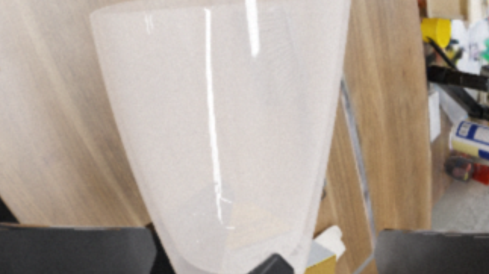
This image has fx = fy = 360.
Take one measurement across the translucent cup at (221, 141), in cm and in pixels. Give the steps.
Real span ≈ 6.2 cm
Endpoints: (129, 161), (334, 118)
Span in pixels = √((334 − 129)² + (161 − 118)²) = 209 px
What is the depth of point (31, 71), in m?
0.267
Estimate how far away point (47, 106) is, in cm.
28.7
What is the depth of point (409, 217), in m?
0.847
